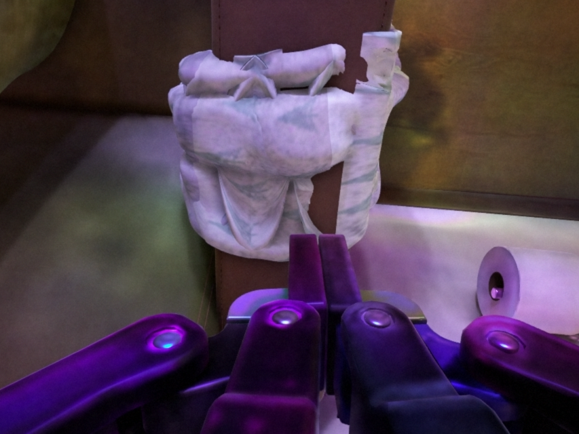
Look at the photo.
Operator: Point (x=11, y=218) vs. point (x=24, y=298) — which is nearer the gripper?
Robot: Point (x=24, y=298)
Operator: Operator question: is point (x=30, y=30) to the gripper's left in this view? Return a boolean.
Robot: True
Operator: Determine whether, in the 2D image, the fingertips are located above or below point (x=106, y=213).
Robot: Below
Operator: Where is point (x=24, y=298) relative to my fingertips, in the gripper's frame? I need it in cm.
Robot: Left by 20 cm / down by 11 cm / forward by 15 cm
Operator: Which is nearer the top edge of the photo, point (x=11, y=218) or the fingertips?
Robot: Point (x=11, y=218)
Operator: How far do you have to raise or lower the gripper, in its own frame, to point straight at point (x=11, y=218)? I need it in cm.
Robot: Down by 7 cm
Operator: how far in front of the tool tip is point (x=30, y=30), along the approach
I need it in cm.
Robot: Approx. 27 cm
